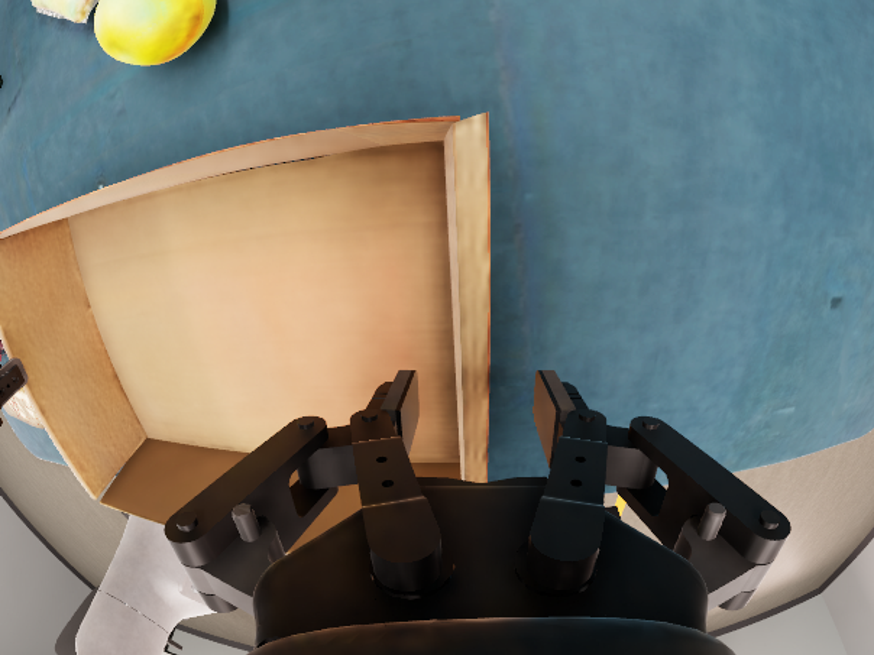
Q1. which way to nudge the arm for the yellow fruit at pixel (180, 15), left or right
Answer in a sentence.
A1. With respect to the fingers, the yellow fruit at pixel (180, 15) is located on the left.

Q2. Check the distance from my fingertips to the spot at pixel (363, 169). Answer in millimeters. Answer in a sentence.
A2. The Euclidean distance from the gripper fingertips to the spot at pixel (363, 169) is 148mm.

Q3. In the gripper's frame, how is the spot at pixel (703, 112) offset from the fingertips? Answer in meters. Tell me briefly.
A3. Go 0.142m right, 0.147m up and 0.083m forward.

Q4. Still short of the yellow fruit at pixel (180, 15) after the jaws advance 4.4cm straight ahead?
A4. no

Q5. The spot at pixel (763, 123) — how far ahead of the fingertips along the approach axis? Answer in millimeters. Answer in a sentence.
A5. Measured along the approach axis, the fingertips are short of the spot at pixel (763, 123) by 82mm.

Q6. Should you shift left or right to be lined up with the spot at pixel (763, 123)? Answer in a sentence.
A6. The lateral correction needed for the spot at pixel (763, 123) is to the right.

